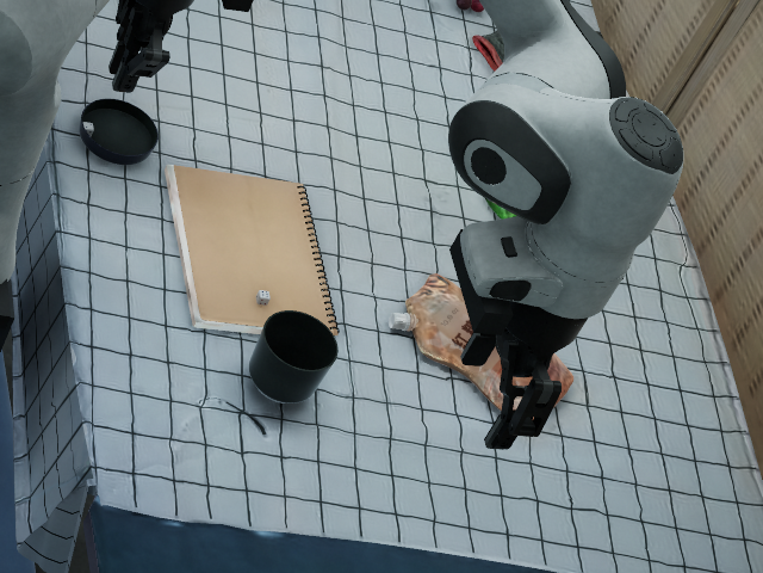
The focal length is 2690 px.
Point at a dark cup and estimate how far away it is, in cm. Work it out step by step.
Pixel: (304, 349)
Endpoints: (271, 399), (312, 316)
Size in the image = sqrt((312 - 271)^2 + (399 - 316)^2) = 93 px
Physical size ≈ 9.0 cm
Distance from the camera = focal length * physical size / size in the image = 2690 * 9.0 / 93 = 260.3 cm
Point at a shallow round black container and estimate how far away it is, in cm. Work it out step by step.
Pixel: (119, 130)
Endpoints: (82, 114), (153, 150)
Size in the image = sqrt((153 - 82)^2 + (150 - 114)^2) = 80 px
Physical size ≈ 8.3 cm
Distance from the camera = focal length * physical size / size in the image = 2690 * 8.3 / 80 = 279.1 cm
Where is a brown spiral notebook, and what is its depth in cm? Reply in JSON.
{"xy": [235, 230], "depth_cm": 268.8}
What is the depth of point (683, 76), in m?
3.178
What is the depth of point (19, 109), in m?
2.318
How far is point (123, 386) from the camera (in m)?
2.504
